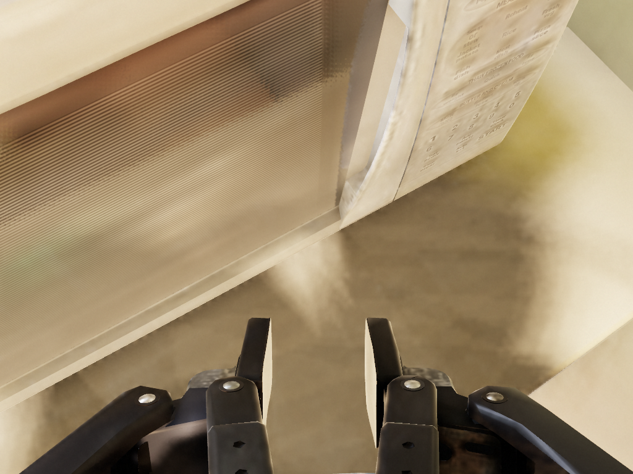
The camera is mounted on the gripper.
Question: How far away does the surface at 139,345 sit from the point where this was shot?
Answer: Approx. 48.2 cm.

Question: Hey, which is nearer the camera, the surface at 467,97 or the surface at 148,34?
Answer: The surface at 148,34.

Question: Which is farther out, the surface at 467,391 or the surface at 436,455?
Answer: The surface at 467,391.

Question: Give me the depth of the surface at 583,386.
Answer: Approx. 91.4 cm.

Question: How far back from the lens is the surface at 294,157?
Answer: Approx. 36.1 cm.

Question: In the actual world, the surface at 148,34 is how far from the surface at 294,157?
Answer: Approx. 13.2 cm.

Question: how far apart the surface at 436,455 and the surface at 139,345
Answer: Approx. 36.5 cm.

